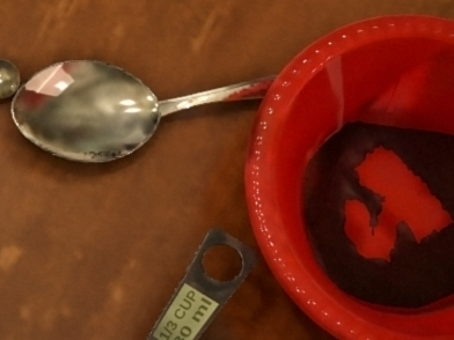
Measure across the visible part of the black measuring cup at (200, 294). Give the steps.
Real size ≈ 2.0 cm
Edge pixels: (179, 282), (222, 306)
Size in pixels = √((222 − 179)² + (306 − 282)²) = 49 px
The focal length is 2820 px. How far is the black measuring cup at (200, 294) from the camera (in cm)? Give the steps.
Distance from the camera = focal length × real size ÷ size in pixels = 2820 × 2.0 ÷ 49 = 115.1 cm
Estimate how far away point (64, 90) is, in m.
1.172
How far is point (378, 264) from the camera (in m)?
1.175
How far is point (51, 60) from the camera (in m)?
1.182
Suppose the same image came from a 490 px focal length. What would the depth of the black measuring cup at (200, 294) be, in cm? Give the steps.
Distance from the camera = focal length × real size ÷ size in pixels = 490 × 2.0 ÷ 49 = 20.0 cm
